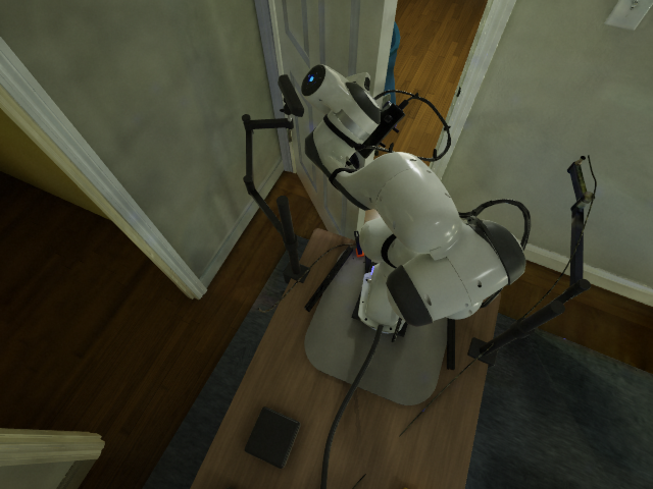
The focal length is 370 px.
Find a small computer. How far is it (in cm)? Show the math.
Pixel: (273, 431)
Edge pixels: (253, 428), (292, 446)
Apparent size = sqrt((292 - 253)^2 + (446 - 428)^2) = 43 px
Physical size: about 11.6 cm
Depth = focal length * physical size / apparent size = 370 * 11.6 / 43 = 99.8 cm
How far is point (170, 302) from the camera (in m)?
2.03
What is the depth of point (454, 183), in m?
1.89
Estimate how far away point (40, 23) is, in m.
0.84
